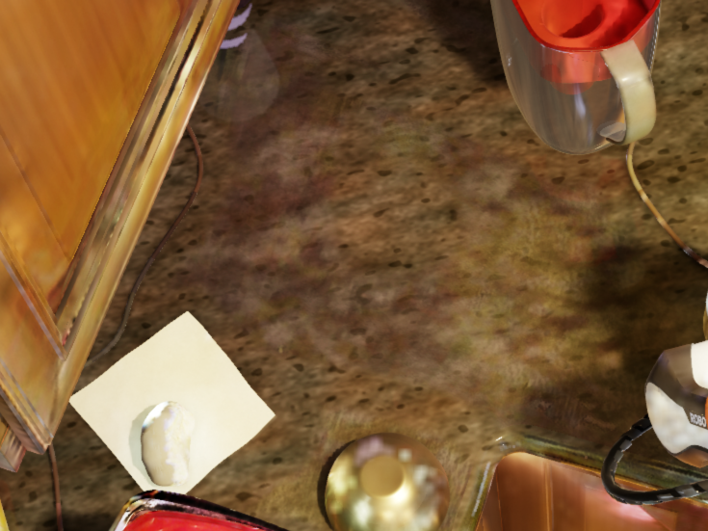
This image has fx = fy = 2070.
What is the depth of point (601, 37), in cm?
201.7
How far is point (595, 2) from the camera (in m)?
2.059
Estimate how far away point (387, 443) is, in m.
1.975
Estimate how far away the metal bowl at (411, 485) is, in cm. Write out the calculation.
Physical span: about 12.0 cm
Opposite edges: (324, 493), (449, 493)
Span in pixels = 449 - 324 = 125 px
Distance from the camera = focal length * physical span / span in pixels = 2070 * 12.0 / 125 = 198.7 cm
